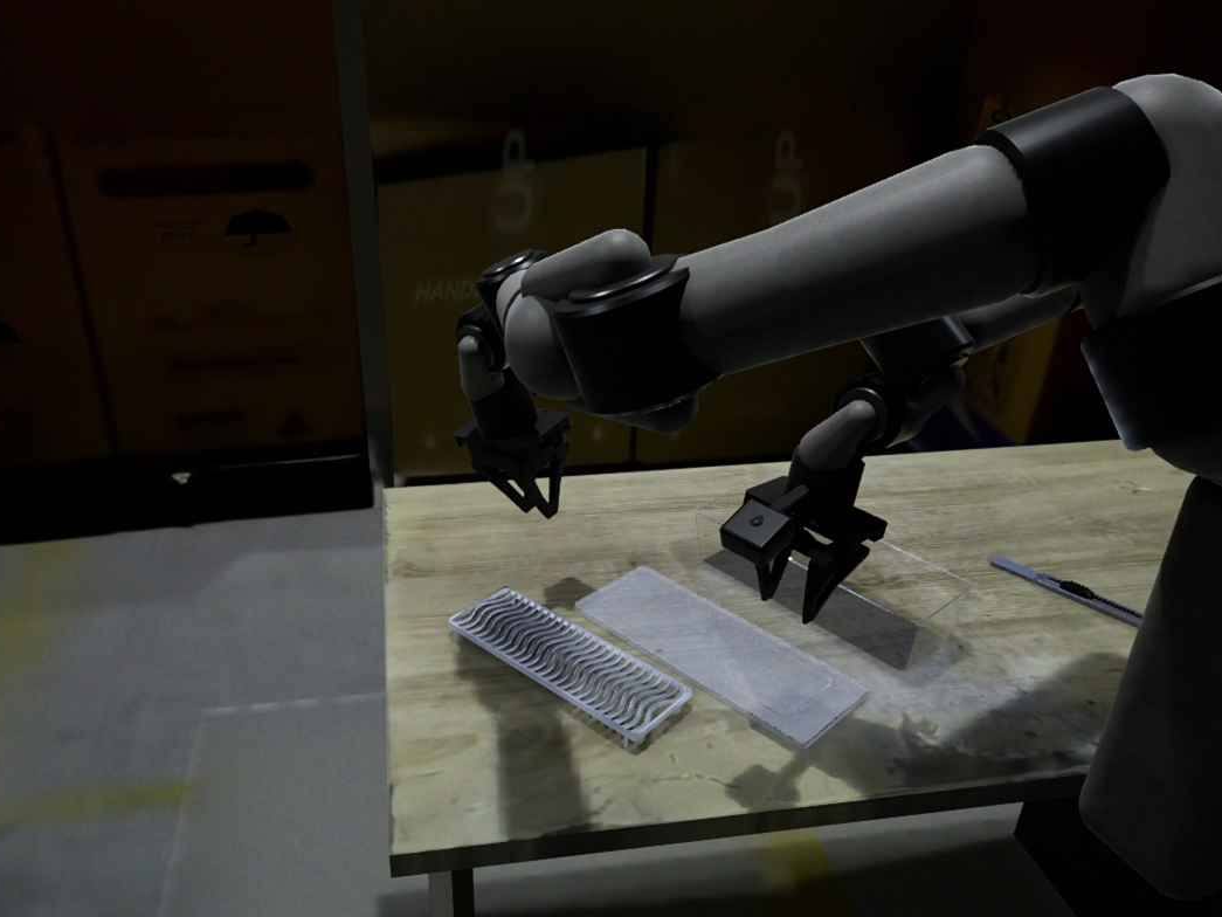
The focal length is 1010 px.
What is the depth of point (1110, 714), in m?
0.67
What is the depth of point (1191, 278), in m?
0.46
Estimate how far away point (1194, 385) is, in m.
0.45
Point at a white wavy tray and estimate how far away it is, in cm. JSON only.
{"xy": [589, 709], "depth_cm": 89.3}
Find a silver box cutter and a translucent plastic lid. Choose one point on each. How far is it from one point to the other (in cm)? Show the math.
Silver box cutter: pixel (1055, 583), depth ≈ 109.9 cm
Translucent plastic lid: pixel (682, 632), depth ≈ 101.1 cm
Offset in the image plane ≈ 42.1 cm
Depth offset = 109.9 - 101.1 = 8.8 cm
Distance = √(offset in the image plane² + depth offset²) = √(42.1² + 8.8²) = 43.0 cm
